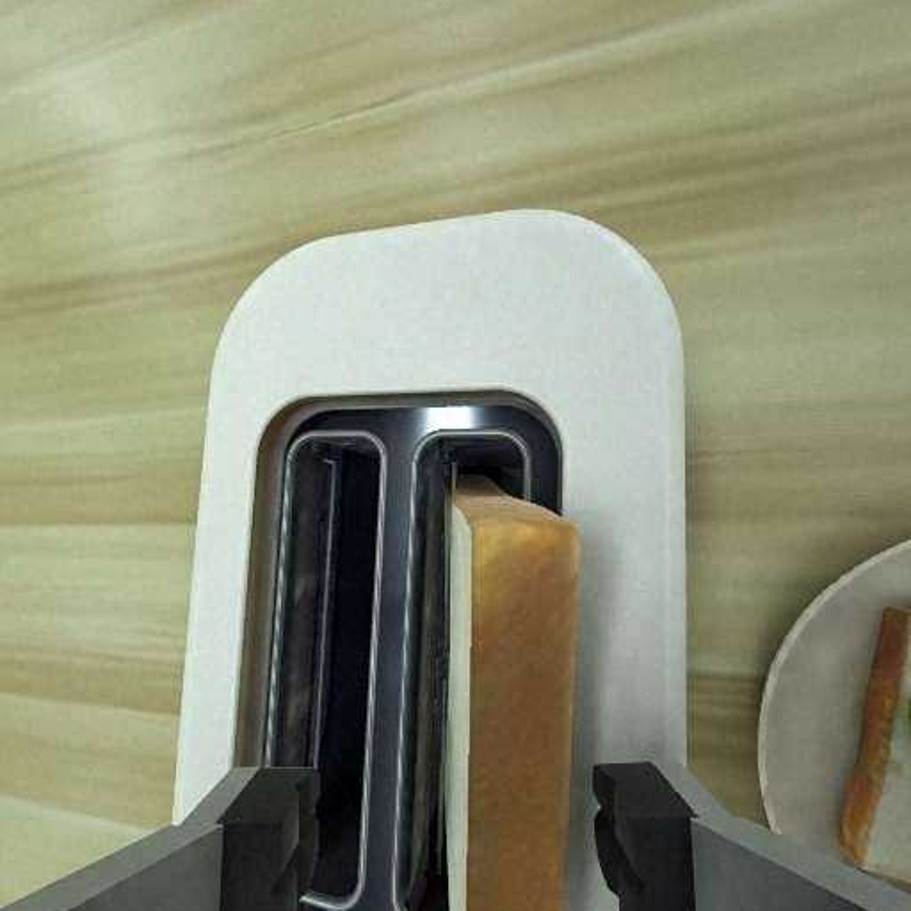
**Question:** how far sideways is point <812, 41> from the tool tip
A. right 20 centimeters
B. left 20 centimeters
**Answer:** A

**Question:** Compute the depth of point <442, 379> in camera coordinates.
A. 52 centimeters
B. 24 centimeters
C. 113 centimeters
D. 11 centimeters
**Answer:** D

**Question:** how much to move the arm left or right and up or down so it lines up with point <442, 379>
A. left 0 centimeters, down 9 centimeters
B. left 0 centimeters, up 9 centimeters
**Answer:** B

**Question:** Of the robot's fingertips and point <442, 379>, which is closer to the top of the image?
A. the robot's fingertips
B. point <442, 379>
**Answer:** B

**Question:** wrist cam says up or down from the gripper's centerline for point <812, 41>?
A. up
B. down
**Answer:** A

